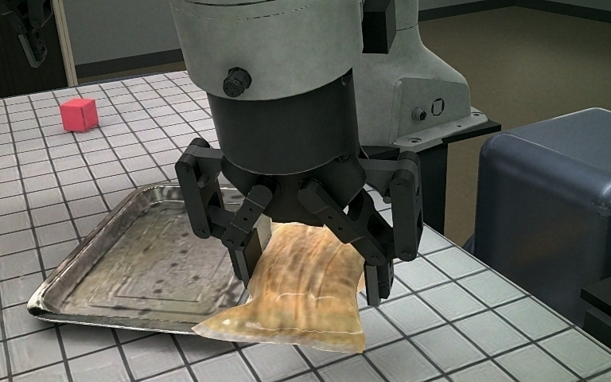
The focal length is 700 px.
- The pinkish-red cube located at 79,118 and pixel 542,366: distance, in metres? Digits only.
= 0.705
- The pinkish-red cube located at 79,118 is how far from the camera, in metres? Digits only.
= 0.953
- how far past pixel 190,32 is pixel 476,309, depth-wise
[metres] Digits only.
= 0.235
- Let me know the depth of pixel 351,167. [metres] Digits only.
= 0.364
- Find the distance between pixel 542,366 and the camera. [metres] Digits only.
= 0.477
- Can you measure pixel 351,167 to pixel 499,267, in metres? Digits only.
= 0.519
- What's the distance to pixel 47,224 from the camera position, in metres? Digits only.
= 0.709
